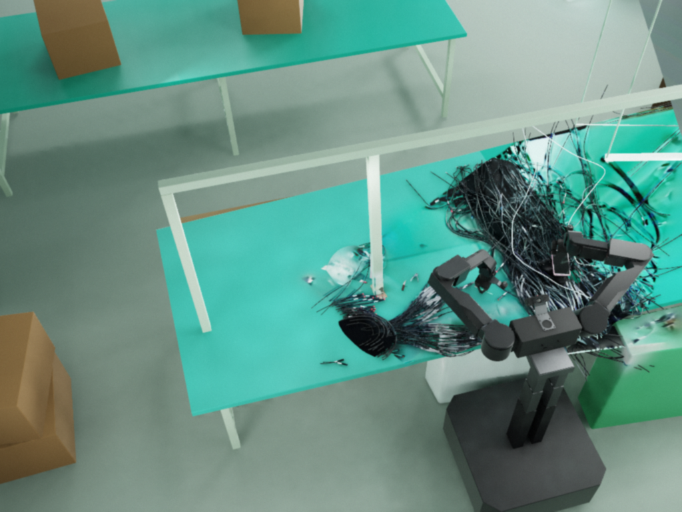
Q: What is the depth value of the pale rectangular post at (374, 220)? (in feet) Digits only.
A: 9.7
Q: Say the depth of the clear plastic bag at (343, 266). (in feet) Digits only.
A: 11.4
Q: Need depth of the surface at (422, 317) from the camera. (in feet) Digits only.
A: 10.6
